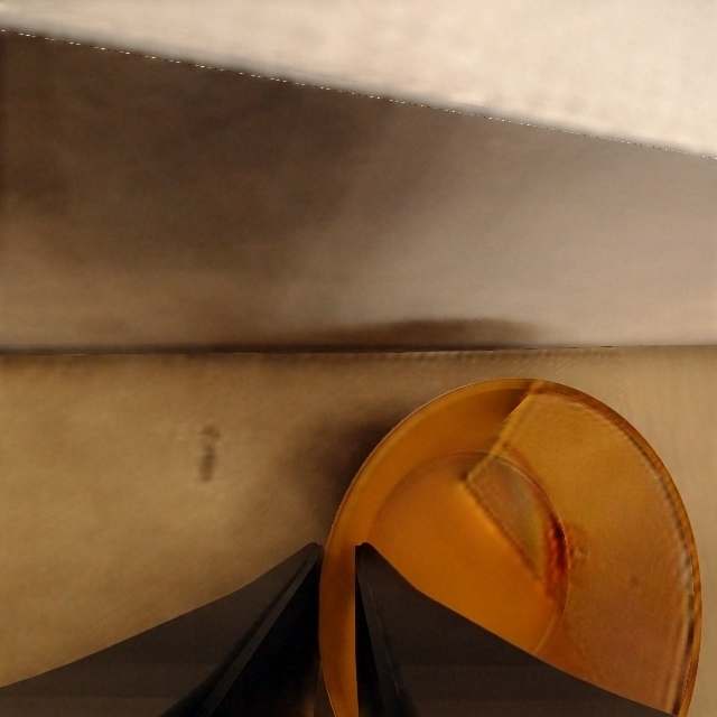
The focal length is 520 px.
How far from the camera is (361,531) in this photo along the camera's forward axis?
100mm

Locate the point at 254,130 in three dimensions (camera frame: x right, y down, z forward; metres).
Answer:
(-0.009, -0.019, 0.044)

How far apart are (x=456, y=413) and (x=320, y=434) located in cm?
4.4

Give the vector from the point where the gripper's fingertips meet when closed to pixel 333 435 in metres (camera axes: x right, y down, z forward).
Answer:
(-0.003, -0.018, 0.036)

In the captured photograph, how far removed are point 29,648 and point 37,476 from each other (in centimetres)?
3.4

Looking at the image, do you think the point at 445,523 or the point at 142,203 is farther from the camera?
the point at 445,523

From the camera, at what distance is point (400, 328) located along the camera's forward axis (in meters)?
0.122

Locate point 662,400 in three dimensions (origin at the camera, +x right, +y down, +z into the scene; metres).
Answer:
(0.100, 0.014, 0.171)

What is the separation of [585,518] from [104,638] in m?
0.108

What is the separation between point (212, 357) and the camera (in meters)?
0.130

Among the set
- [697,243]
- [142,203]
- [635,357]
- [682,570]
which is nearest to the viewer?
[142,203]

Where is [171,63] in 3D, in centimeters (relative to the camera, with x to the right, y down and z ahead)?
(-1.3, -2.0, 3.6)

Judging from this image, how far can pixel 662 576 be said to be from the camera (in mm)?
108

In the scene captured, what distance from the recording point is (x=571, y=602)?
12.0 cm

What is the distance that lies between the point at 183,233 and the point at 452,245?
36mm

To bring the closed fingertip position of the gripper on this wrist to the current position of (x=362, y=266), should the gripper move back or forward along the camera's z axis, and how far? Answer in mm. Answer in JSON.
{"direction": "back", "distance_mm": 20}

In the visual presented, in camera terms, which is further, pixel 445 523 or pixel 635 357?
pixel 635 357

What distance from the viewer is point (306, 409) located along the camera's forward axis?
13.4cm

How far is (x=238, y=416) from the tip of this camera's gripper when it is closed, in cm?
4.6

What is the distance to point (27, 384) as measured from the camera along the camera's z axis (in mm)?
117

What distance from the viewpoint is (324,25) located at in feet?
0.128

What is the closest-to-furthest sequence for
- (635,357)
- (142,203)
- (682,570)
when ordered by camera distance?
(142,203) < (682,570) < (635,357)

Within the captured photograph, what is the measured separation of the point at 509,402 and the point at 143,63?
0.086 m

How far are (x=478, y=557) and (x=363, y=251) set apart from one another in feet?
0.261

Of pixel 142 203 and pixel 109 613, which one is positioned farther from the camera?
pixel 109 613

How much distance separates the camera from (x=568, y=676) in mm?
34

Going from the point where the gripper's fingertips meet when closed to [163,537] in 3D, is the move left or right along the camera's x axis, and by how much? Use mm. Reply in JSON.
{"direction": "left", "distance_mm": 40}
